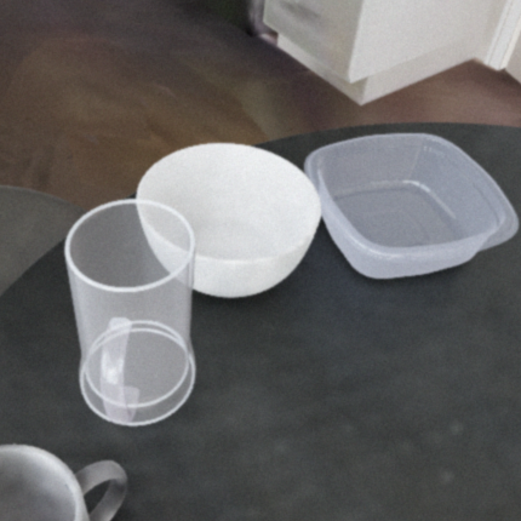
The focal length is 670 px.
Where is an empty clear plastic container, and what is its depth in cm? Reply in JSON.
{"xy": [401, 194], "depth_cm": 71.2}
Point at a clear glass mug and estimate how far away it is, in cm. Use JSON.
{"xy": [141, 281], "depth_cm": 53.0}
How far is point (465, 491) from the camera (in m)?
0.488
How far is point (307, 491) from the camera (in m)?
0.488
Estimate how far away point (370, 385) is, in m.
0.550
